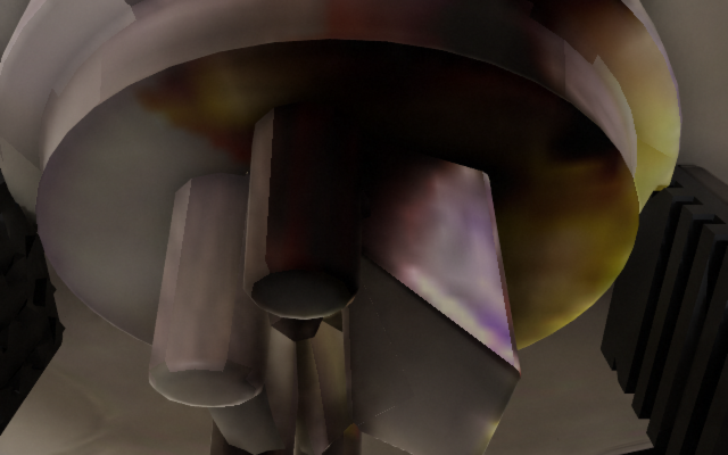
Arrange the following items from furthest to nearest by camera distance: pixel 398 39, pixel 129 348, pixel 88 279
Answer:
pixel 129 348 > pixel 88 279 > pixel 398 39

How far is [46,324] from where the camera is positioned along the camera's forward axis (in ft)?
0.241

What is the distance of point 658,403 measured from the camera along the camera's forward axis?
0.064 m

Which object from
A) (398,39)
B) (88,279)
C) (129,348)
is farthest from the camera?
(129,348)

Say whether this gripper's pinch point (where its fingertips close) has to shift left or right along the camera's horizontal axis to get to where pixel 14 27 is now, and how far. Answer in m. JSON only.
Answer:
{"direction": "left", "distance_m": 0.027}

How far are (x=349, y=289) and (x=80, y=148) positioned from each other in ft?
0.080

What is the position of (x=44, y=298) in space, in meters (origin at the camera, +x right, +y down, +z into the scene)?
(-0.035, 0.008, 0.071)

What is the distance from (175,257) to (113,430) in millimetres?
110

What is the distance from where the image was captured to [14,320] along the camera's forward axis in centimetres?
6.7

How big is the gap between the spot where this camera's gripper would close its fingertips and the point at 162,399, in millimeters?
71

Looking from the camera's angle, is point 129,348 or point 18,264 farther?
point 129,348

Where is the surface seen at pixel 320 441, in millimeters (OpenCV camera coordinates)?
(-4, 22, 66)

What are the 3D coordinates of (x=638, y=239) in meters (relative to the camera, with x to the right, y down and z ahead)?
(0.029, 0.001, 0.069)

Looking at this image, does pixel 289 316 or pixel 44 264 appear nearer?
pixel 289 316

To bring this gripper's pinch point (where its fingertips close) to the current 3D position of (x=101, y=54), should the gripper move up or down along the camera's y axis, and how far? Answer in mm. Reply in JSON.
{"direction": "up", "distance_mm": 17}

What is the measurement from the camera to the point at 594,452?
161 millimetres

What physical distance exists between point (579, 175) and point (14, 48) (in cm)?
4.6

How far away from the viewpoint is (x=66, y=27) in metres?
0.049

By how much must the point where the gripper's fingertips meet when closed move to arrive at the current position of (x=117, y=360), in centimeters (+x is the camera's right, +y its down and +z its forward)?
(-4.0, 1.9, 3.7)

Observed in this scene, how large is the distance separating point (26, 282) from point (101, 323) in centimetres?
3.3

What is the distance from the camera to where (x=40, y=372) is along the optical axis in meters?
0.072

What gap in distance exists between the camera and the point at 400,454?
0.157 metres

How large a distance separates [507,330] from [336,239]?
1.4cm

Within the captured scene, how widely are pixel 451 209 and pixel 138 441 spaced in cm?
12.6

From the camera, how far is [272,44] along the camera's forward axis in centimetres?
4.2

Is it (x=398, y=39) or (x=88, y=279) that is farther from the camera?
(x=88, y=279)

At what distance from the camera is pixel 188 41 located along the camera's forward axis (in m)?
0.044
